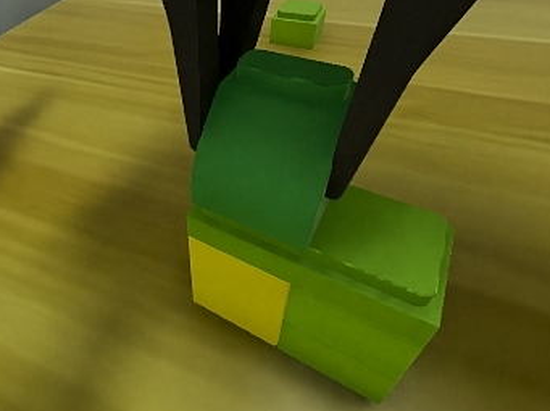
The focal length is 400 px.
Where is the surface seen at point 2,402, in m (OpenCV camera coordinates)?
(-0.086, 0.061, 0.114)

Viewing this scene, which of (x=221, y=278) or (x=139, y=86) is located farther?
(x=139, y=86)

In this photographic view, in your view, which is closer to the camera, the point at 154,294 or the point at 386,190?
the point at 154,294

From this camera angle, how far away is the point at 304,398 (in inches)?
5.23

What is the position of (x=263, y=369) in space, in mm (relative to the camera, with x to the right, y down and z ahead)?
(-7, 50, 136)

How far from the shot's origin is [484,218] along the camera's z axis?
0.631ft

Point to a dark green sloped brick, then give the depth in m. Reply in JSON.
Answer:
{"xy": [268, 113], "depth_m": 0.092}

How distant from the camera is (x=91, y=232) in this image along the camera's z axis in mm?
158

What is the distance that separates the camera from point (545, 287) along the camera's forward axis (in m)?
0.173

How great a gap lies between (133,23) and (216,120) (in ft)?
0.883

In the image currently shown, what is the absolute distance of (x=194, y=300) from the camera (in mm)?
146

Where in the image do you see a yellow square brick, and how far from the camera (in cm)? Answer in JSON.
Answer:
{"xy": [254, 298], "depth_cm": 12.6}

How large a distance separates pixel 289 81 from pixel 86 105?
0.178m

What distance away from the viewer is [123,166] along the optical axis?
18.7cm

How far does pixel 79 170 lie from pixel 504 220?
0.188 m

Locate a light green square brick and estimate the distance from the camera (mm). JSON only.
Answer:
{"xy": [355, 340], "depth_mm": 118}

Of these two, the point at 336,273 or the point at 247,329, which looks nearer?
the point at 336,273

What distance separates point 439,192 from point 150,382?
5.69 inches

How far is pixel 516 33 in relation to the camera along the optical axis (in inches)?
12.57

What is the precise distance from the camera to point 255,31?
10.7 centimetres
